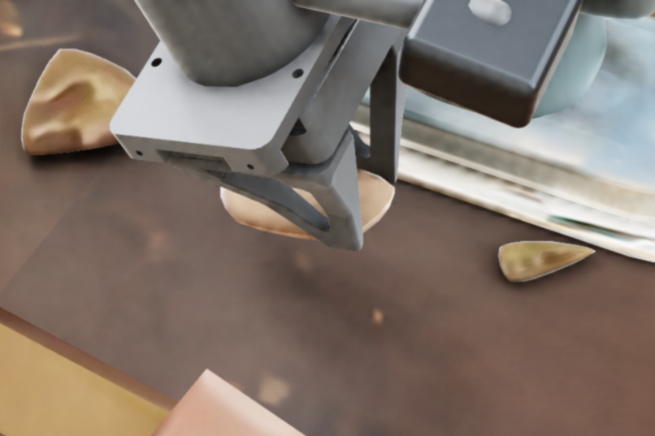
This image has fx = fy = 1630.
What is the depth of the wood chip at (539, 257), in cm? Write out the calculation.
Actual span ≈ 3.5 cm
Edges: (500, 265), (588, 248)
Span in pixels = √((588 − 500)² + (265 − 248)²) = 90 px
Distance from the camera = focal length × actual span ÷ span in pixels = 1630 × 3.5 ÷ 90 = 63.4 cm
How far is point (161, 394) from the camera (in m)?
0.570
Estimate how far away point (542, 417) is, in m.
0.601
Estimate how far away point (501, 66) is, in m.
0.461
